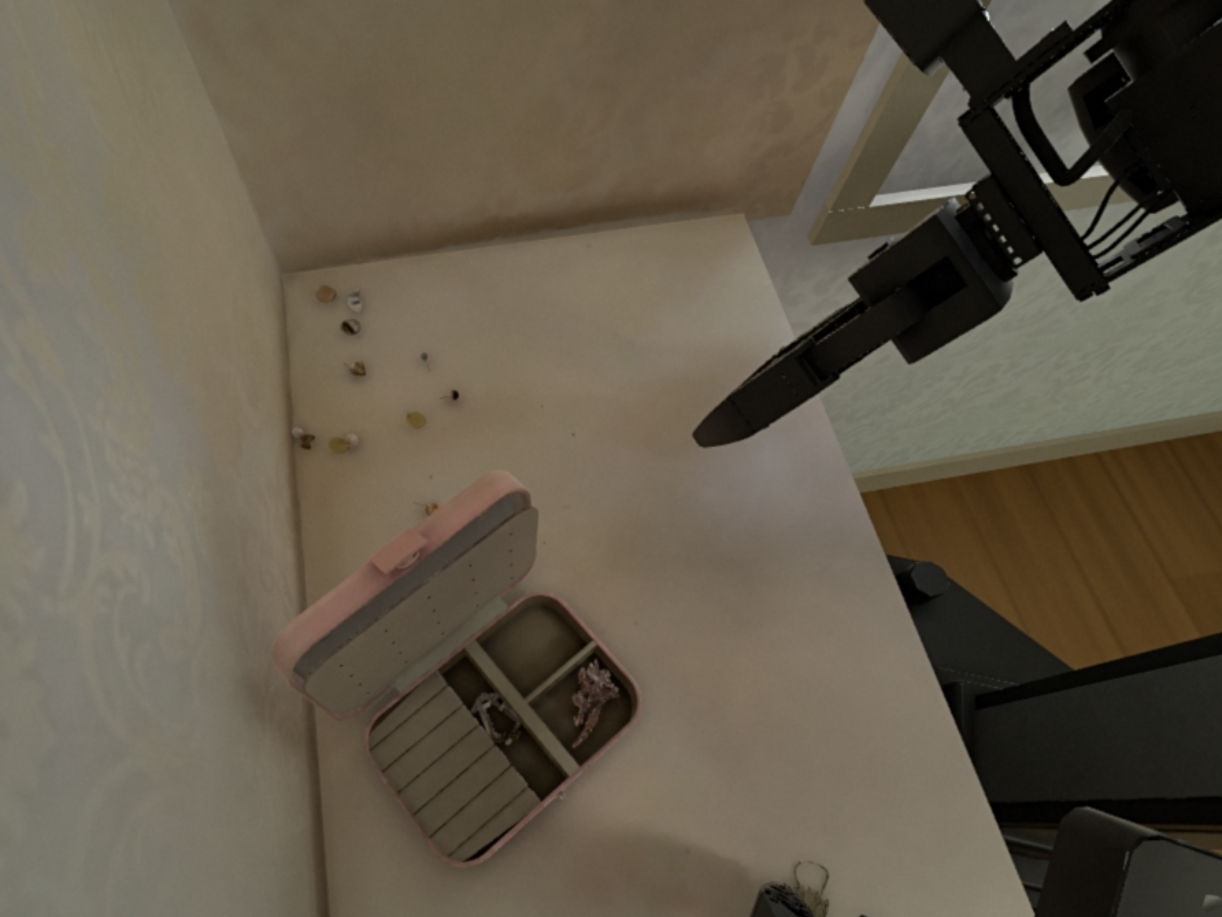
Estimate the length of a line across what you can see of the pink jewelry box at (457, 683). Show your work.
Real span ~ 16.1 cm
Opposite edges: (367, 758), (561, 599)
Span in the image = sqrt((561 - 367)**2 + (758 - 599)**2) = 251 px
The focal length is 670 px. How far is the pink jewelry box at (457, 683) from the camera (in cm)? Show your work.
Depth = focal length * real span / span in the image = 670 * 16.1 / 251 = 43.0 cm
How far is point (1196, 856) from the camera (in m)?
0.182
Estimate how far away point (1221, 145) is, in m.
0.261
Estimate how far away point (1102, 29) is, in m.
0.272
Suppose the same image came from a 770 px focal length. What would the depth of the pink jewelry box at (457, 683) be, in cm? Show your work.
Depth = focal length * real span / span in the image = 770 * 16.1 / 251 = 49.4 cm
